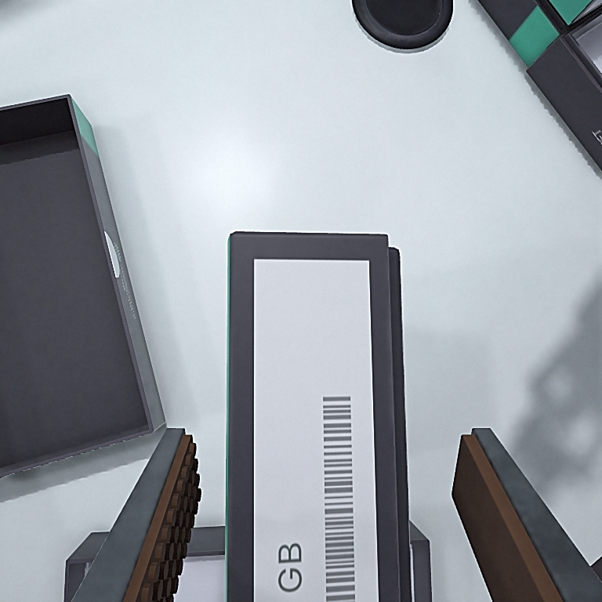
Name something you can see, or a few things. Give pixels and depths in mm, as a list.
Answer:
- dark box [281, 539]: 97 mm

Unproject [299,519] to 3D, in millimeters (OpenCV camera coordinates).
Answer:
(0, 47, 98)

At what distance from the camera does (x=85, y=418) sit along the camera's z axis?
0.921ft

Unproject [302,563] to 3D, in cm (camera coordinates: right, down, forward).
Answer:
(0.0, 5.5, 9.7)

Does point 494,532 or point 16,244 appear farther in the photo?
point 16,244

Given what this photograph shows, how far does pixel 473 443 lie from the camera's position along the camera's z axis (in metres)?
0.109

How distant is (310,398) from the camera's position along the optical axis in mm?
101

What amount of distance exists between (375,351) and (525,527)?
0.044m

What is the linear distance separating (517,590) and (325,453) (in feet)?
0.139

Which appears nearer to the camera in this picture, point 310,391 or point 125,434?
point 310,391

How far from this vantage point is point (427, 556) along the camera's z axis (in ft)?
0.845

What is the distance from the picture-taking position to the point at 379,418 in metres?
0.103

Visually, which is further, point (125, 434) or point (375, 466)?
point (125, 434)

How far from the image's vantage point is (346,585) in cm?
9.8

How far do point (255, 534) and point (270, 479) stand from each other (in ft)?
0.038

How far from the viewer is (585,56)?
301 mm

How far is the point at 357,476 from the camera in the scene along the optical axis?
101mm

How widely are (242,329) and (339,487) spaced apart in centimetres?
4.0
